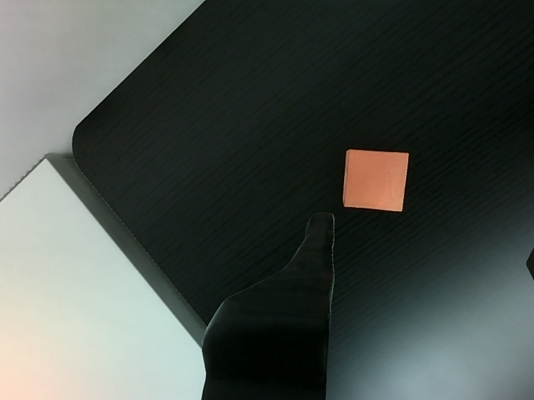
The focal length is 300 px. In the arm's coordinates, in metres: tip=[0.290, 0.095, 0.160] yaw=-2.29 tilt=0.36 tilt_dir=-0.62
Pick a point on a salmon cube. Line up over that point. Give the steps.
Salmon cube: pixel (386, 176)
Spot straight below the gripper: (383, 205)
Gap right in the image ~ -0.006 m
Gap up in the image ~ 0.022 m
Image right, in the arm's axes = (cos(yaw), sin(yaw)) = (cos(-2.29), sin(-2.29)) = (-0.659, -0.752)
Image up, in the arm's axes = (-sin(yaw), cos(yaw)) = (0.752, -0.659)
Move = gap right * image right + gap up * image up = -0.006 * (-0.659, -0.752) + 0.022 * (0.752, -0.659) = (0.020, -0.010) m
Target = tip + move = (0.290, 0.095) + (0.020, -0.010) = (0.310, 0.085) m
Length of the move = sqrt(0.020**2 + (-0.010)**2) = 0.022 m
Lined up before moving (within 0.02 m)? 0.022 >= 0.02, so no
